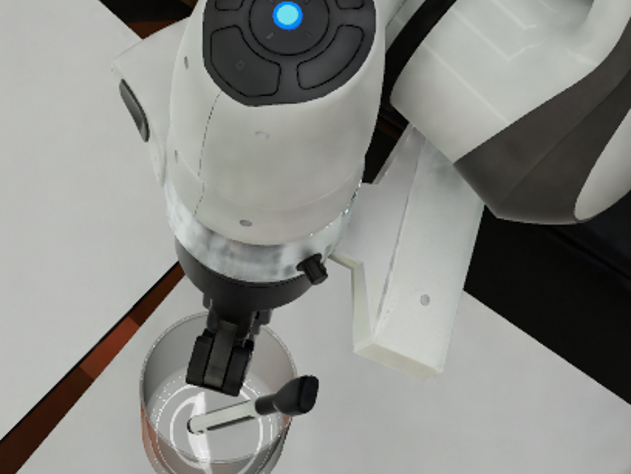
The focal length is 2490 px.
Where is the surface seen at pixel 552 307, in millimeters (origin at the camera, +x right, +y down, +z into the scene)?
(202, 60, 2115)

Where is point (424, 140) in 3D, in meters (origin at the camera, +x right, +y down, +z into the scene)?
(0.051, -0.045, 1.154)

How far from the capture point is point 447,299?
3.724 feet

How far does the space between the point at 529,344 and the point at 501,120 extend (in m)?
0.424

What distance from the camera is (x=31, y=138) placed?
145.6 centimetres

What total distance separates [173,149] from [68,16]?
42.5 cm

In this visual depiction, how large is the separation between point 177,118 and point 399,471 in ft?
1.384

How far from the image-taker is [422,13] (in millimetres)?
1028

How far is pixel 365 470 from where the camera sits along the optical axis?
1.397 meters

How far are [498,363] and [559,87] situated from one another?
434 millimetres

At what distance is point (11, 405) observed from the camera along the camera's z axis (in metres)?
1.397

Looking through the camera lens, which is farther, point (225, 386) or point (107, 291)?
point (107, 291)

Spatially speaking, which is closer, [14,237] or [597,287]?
[14,237]

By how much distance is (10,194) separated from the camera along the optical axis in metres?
1.443

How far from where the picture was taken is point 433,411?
1.412 meters

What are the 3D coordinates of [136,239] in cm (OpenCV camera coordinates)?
(-10.3, 0.1, 143.8)

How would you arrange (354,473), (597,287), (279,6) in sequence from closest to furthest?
(279,6) → (354,473) → (597,287)

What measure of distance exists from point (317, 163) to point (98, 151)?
0.462 metres

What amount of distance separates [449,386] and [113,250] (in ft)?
0.683

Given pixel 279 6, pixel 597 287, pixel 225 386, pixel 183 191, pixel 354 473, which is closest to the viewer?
pixel 279 6

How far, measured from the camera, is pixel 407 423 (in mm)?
1409

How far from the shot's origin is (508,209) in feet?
3.428

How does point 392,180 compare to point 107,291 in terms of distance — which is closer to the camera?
point 392,180
